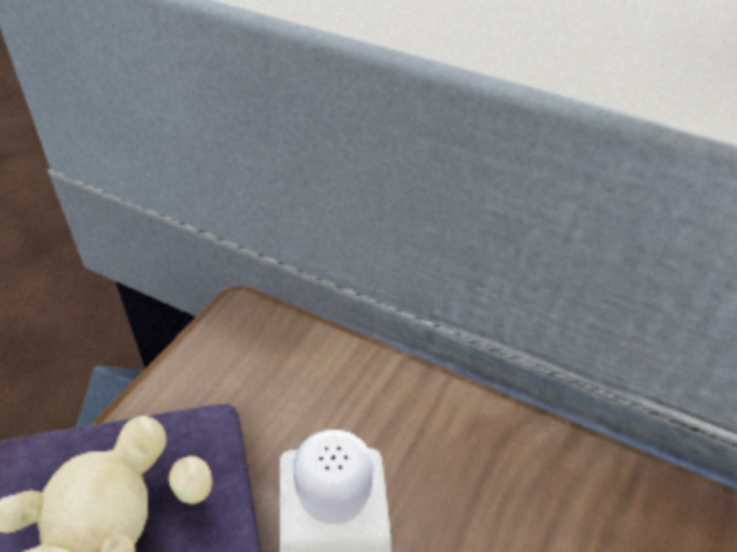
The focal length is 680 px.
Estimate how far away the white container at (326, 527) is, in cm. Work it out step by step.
Real span ≈ 2.9 cm
Opposite edges: (279, 527), (389, 527)
Apparent span = 389 - 279 = 110 px
Distance from the camera = focal length * real span / apparent span = 680 * 2.9 / 110 = 17.9 cm
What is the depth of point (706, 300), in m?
0.211
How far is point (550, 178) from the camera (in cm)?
21.1
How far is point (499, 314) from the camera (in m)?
0.260
